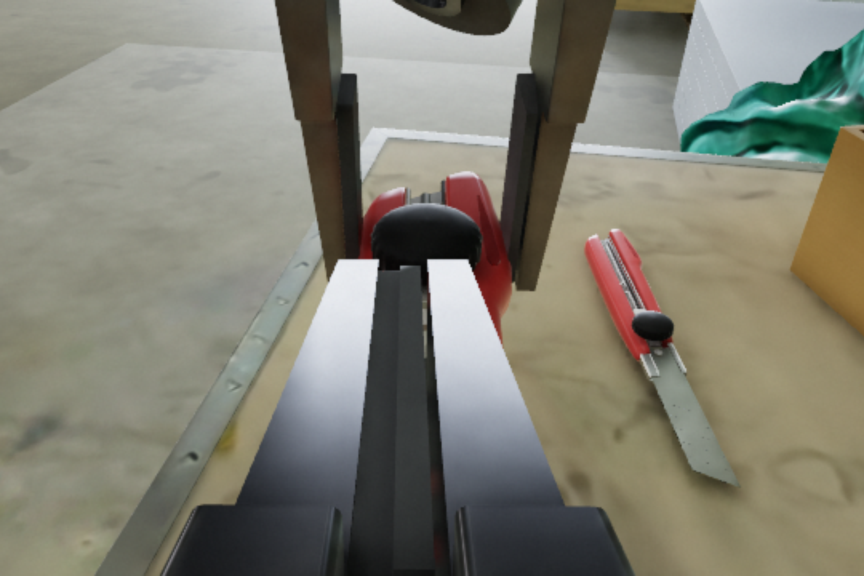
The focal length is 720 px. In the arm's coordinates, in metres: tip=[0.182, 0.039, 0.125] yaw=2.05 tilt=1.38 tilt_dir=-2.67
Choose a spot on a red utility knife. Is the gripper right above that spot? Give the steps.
Red utility knife: at (616, 258)
Where the gripper would land: (400, 569)
Error right in the image ≈ 0.142 m
Error up in the image ≈ 0.351 m
Image right, in the arm's axes = (cos(yaw), sin(yaw)) = (cos(2.05), sin(2.05)) = (-0.461, 0.887)
Image up, in the arm's axes = (-sin(yaw), cos(yaw)) = (-0.887, -0.461)
Move = error right × image right + error up × image up = 0.142 × (-0.461, 0.887) + 0.351 × (-0.887, -0.461) = (-0.377, -0.036) m
Goal = tip + move = (0.182, 0.039) + (-0.377, -0.036) = (-0.195, 0.003) m
Length of the move = √((-0.377)² + (-0.036)²) = 0.379 m
Lined up (within 0.02 m)? 0.379 ≥ 0.02, so no
